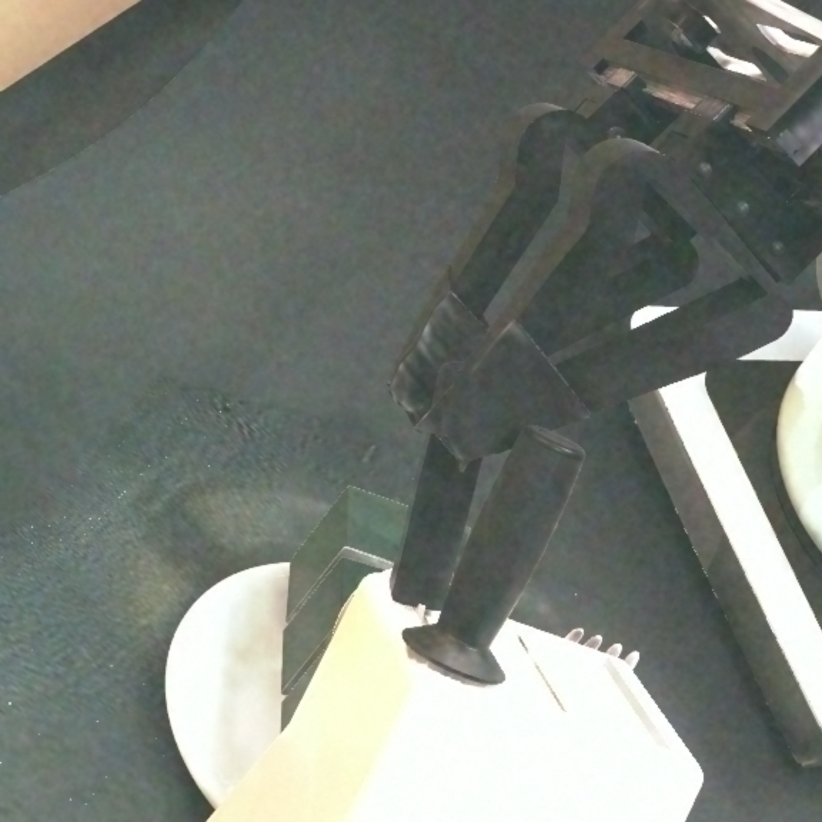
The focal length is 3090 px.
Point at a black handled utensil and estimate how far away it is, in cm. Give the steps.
Pixel: (533, 473)
Edge pixels: (446, 670), (563, 436)
Size in the image = sqrt((563 - 446)^2 + (670 - 436)^2) = 262 px
True size ≈ 5.5 cm
Depth = focal length * true size / size in the image = 3090 * 5.5 / 262 = 64.9 cm
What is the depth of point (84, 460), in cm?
82.3
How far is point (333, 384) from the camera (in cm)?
88.7
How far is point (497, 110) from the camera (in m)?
1.001
